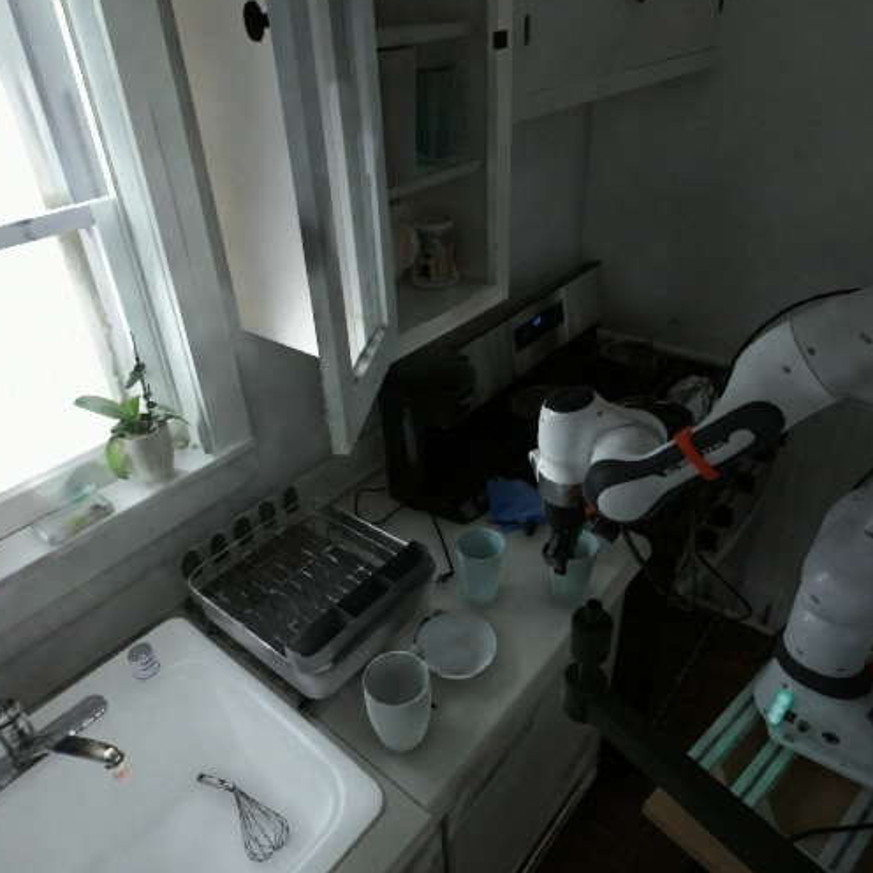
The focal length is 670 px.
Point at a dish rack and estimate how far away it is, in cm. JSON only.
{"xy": [386, 632], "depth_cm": 112.2}
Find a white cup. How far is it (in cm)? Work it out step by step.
Position in the image: (409, 697)
Opposite edges: (390, 651), (409, 749)
Size in pixels = √((409 - 390)² + (749 - 651)²) = 100 px
Real size ≈ 14.7 cm
Depth = focal length · real size / size in pixels = 670 · 14.7 / 100 = 98.5 cm
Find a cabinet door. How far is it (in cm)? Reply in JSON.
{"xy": [671, 22], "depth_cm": 141.7}
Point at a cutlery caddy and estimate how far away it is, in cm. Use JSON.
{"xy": [412, 558], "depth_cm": 120.7}
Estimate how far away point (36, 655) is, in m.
1.130
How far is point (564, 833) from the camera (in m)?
1.784
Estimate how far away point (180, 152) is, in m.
1.035
